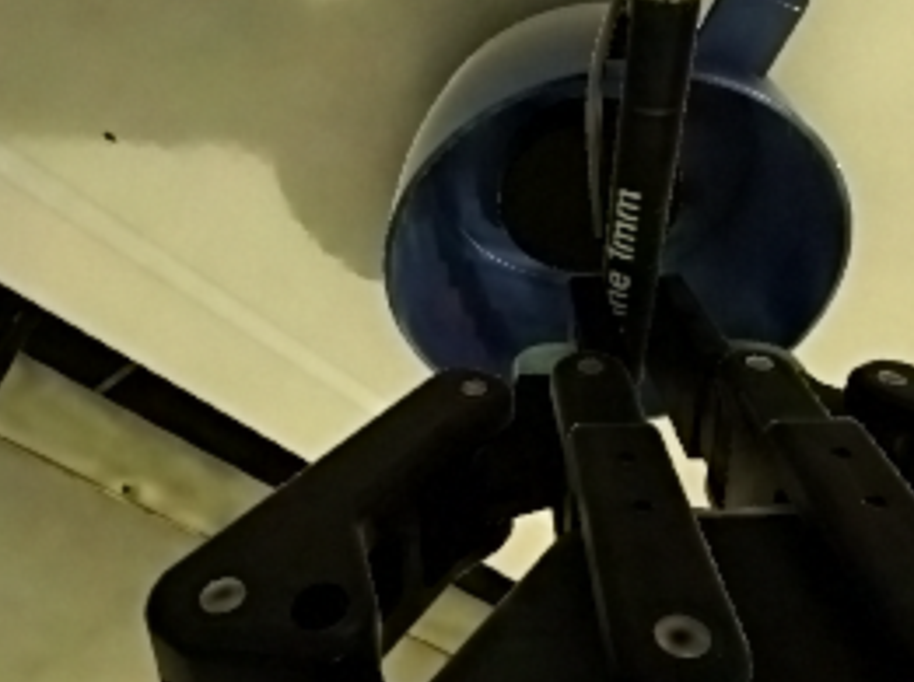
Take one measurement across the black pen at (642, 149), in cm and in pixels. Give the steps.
Physical size ≈ 1.6 cm
Endpoints: (588, 141), (678, 155)
Apparent size = √((678 - 588)² + (155 - 141)²) = 91 px
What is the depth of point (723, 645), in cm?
6.9
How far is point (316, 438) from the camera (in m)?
0.296
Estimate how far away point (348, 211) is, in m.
0.235
